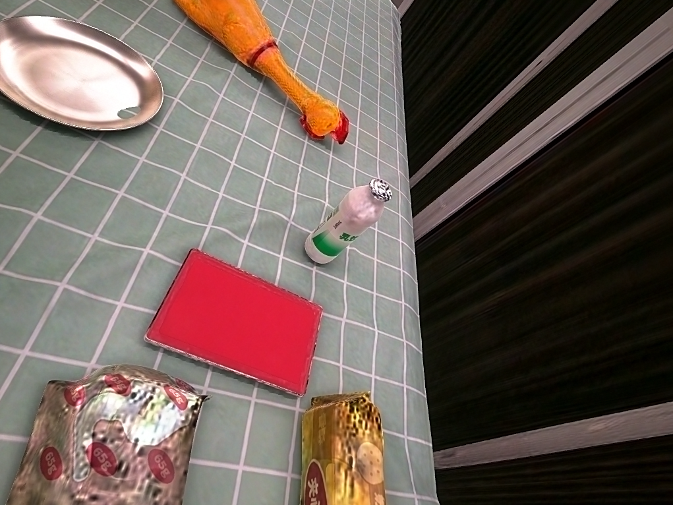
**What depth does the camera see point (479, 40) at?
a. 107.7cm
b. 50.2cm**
a

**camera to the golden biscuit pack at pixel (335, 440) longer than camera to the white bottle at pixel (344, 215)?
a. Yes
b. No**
b

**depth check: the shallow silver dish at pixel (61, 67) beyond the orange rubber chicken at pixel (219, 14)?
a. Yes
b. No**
b

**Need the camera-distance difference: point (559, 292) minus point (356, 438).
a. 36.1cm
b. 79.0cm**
a

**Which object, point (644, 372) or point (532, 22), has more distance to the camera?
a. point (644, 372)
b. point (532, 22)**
b

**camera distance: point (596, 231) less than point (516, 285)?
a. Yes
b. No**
a

